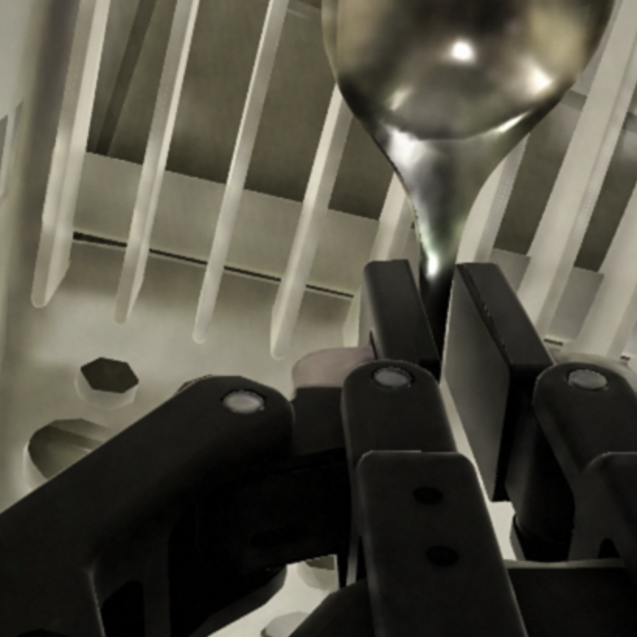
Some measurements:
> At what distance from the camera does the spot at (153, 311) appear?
~0.218 meters
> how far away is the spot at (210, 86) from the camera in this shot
~0.211 meters
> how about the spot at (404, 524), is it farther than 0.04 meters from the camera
yes
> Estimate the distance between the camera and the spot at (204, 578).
~0.129 meters
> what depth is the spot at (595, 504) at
~0.110 meters
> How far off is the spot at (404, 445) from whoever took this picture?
~0.116 meters
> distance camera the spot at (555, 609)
~0.098 meters
